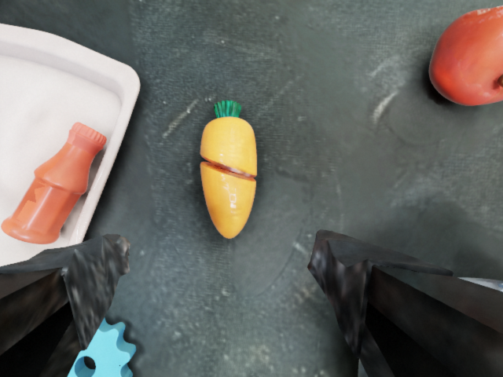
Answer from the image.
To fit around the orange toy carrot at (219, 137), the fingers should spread 3.1 centimeters.
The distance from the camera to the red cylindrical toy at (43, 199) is 12.5 centimeters.
